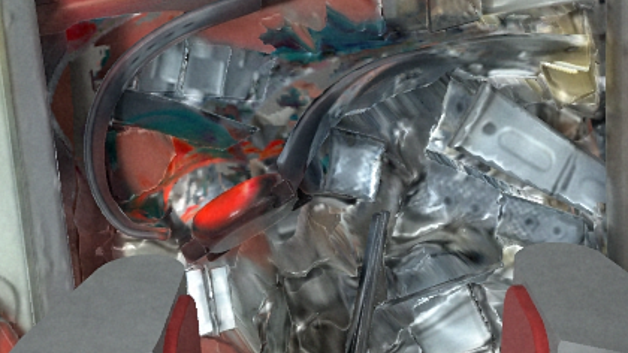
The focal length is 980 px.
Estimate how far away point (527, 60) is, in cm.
29.6
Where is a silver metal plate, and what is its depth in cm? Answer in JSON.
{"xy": [524, 148], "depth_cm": 29.2}
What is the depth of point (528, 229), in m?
0.295
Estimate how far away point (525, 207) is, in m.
0.294
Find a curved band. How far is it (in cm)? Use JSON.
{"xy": [513, 60], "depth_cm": 29.8}
